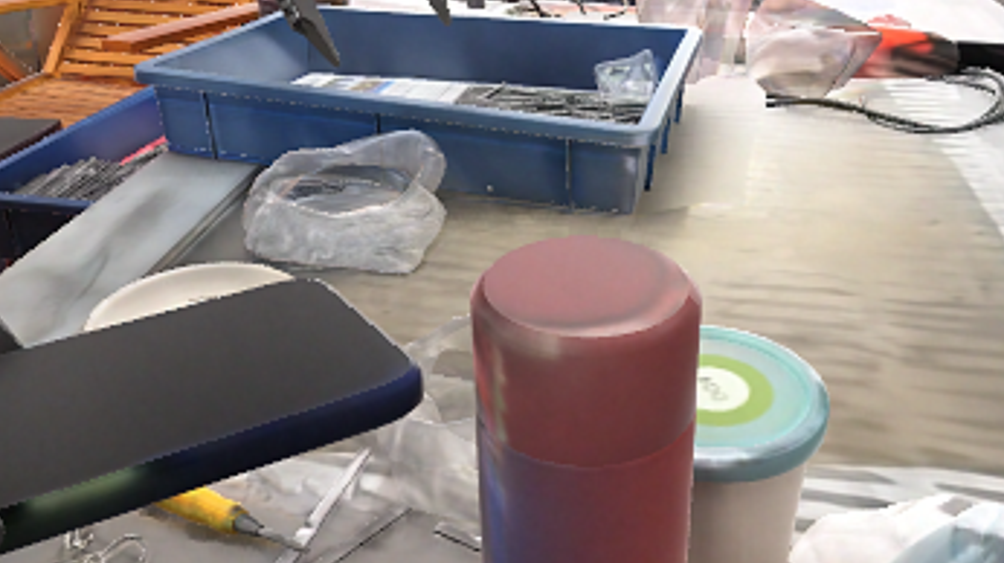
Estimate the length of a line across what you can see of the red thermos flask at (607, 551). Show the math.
Physical size ≈ 6.0 cm
Edges: (481, 551), (687, 551)
Apparent size = 687 − 481 = 206 px
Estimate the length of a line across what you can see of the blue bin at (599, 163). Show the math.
Physical size ≈ 42.6 cm
Edges: (153, 91), (678, 120)
Apparent size = √((678 − 153)² + (120 − 91)²) = 526 px
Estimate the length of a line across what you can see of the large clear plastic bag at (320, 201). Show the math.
Physical size ≈ 13.5 cm
Edges: (247, 201), (438, 201)
Apparent size = 438 − 247 = 191 px
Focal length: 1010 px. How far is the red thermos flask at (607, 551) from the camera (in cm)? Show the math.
Depth = focal length × physical size ÷ apparent size = 1010 × 6.0 ÷ 206 = 29.4 cm
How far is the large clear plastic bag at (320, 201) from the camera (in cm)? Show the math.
Depth = focal length × physical size ÷ apparent size = 1010 × 13.5 ÷ 191 = 71.4 cm
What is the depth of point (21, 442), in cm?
20.7
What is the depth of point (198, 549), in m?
0.44
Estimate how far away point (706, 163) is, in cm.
84.4
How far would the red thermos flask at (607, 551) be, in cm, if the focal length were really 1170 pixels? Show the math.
Depth = focal length × physical size ÷ apparent size = 1170 × 6.0 ÷ 206 = 34.1 cm
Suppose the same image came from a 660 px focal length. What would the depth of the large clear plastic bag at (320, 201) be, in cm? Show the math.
Depth = focal length × physical size ÷ apparent size = 660 × 13.5 ÷ 191 = 46.6 cm
